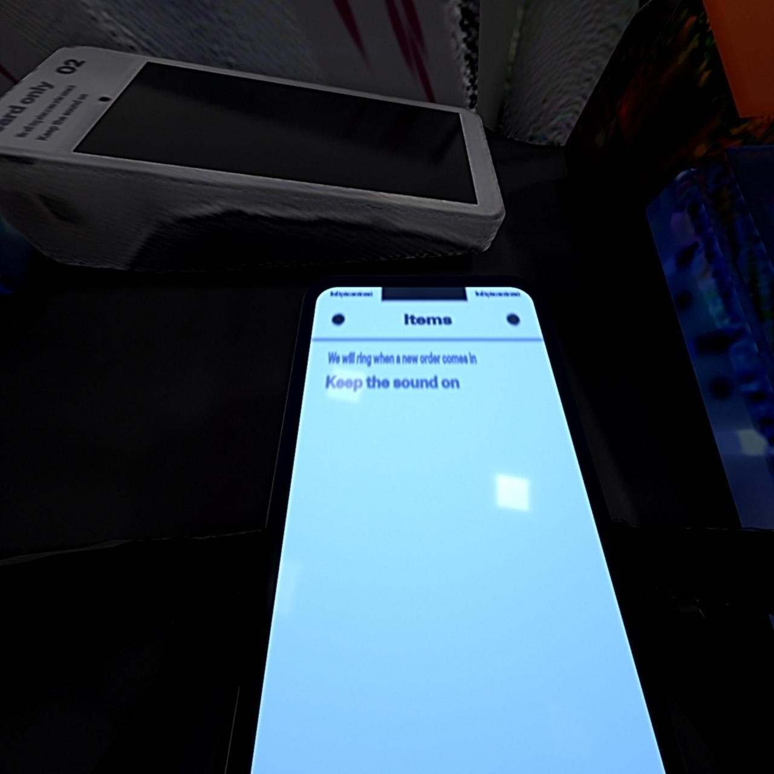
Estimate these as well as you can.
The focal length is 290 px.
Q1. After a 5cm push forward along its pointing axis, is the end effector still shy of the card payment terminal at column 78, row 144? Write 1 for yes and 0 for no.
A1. 0

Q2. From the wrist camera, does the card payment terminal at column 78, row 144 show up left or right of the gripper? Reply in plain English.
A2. Relative to the end effector, the card payment terminal at column 78, row 144 falls on the left.

